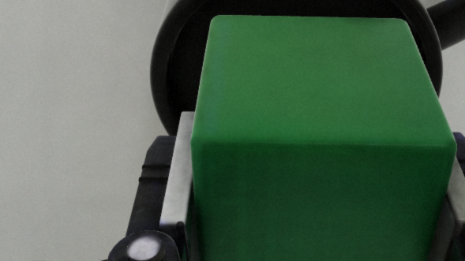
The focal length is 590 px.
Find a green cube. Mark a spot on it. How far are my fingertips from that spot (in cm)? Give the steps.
Where the fingertips would meet: pixel (307, 131), depth ≈ 14.8 cm
Green cube: pixel (359, 188), depth ≈ 11.3 cm
Ahead = object depth - fingertip depth = 11.3 - 14.8 = -3.5 cm
Right of the fingertips ≈ 0.8 cm
Down from the fingertips ≈ 0.6 cm
Straight-line distance = √(ahead² + right² + down²) = √((-3.5)² + 0.8² + 0.6²) = 3.6 cm
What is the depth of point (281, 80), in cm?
12.4
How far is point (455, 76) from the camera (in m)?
0.28
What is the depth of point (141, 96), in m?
0.28
